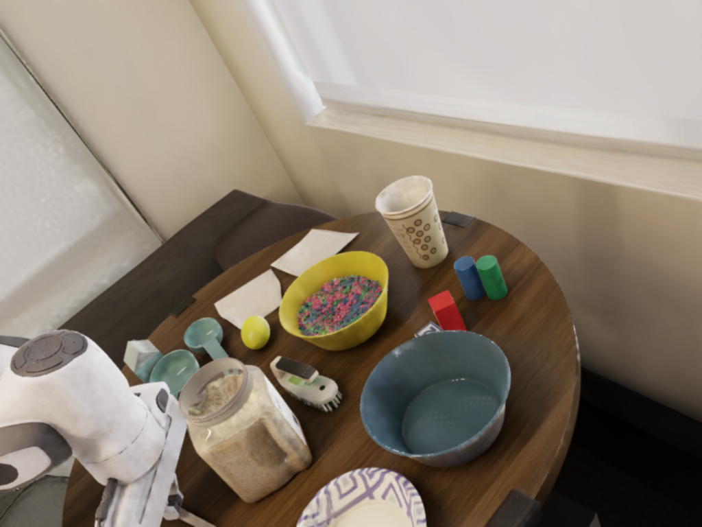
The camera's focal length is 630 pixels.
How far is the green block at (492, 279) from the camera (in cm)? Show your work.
True size ≈ 6.4 cm
Opposite edges: (484, 256), (500, 299)
Size in the image = √((500 − 484)² + (299 − 256)²) = 46 px
Depth = focal length × true size / size in the image = 630 × 6.4 / 46 = 87.7 cm
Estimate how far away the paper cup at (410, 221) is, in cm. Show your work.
True size ≈ 14.2 cm
Opposite edges: (400, 179), (421, 268)
Size in the image = √((421 − 400)² + (268 − 179)²) = 91 px
Depth = focal length × true size / size in the image = 630 × 14.2 / 91 = 98.3 cm
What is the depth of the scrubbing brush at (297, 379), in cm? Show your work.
True size ≈ 10.4 cm
Opposite edges: (271, 362), (335, 403)
Size in the image = √((335 − 271)² + (403 − 362)²) = 76 px
Depth = focal length × true size / size in the image = 630 × 10.4 / 76 = 86.2 cm
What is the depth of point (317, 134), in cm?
209.2
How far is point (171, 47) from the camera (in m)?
2.143
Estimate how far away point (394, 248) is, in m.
1.058
